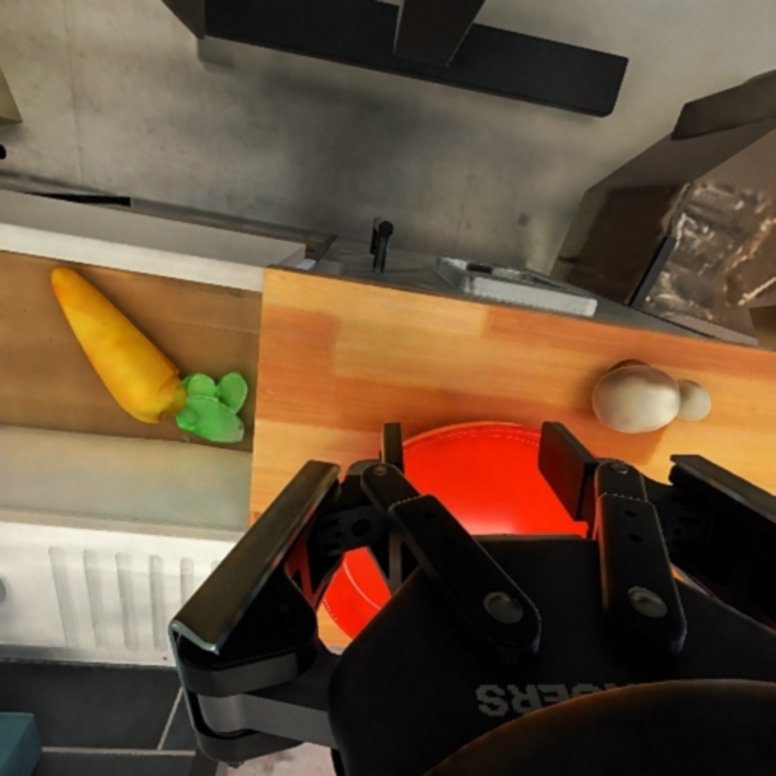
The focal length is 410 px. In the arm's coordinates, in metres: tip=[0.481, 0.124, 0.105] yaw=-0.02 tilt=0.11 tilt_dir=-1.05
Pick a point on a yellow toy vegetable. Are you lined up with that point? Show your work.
Yellow toy vegetable: at (108, 350)
Where the gripper would land: (448, 394)
Error right in the picture ≈ -0.203 m
Error up in the picture ≈ 0.012 m
Picture right, in the arm's axes = (cos(yaw), sin(yaw)) = (cos(-0.02), sin(-0.02)) = (1.000, -0.020)
Picture up, in the arm's axes = (-sin(yaw), cos(yaw)) = (0.020, 1.000)
Move = error right × picture right + error up × picture up = -0.203 × (1.000, -0.020) + 0.012 × (0.020, 1.000) = (-0.203, 0.016) m
Goal = tip + move = (0.481, 0.124) + (-0.203, 0.016) = (0.278, 0.140) m
Distance to move = √((-0.203)² + 0.016²) = 0.204 m
Lined up (within 0.02 m)? 0.204 ≥ 0.02, so no
